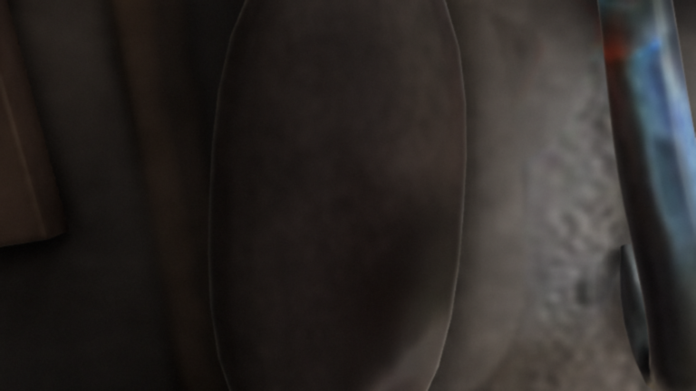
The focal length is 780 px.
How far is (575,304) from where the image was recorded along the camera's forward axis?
0.193 m

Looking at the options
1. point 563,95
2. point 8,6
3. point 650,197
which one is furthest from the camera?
point 8,6

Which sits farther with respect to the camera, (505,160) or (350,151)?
(505,160)

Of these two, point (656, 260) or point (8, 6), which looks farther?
point (8, 6)

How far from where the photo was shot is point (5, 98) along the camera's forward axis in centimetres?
22.0

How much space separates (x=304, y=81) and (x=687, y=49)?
0.314 feet

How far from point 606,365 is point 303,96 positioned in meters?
0.104

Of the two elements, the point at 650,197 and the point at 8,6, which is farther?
the point at 8,6

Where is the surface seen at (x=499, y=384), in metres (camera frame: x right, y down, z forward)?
(0.038, 0.047, 0.195)

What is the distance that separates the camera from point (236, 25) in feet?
0.544

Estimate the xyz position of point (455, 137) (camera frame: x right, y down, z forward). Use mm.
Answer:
(22, -12, 164)

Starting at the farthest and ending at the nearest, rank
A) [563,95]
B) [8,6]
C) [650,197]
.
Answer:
[8,6] > [563,95] > [650,197]

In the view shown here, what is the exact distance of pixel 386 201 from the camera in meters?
0.159

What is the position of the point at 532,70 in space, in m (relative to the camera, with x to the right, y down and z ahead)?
(0.044, -0.030, 0.187)

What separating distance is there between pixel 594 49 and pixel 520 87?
0.020 meters

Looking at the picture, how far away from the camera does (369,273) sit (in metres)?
0.160

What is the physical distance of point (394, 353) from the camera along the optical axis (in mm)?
164

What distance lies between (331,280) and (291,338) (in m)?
0.015

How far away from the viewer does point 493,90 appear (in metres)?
0.188

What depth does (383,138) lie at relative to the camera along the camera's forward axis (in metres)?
0.158

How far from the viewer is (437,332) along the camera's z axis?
0.552 feet

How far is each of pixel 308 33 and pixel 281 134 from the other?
2.1 cm
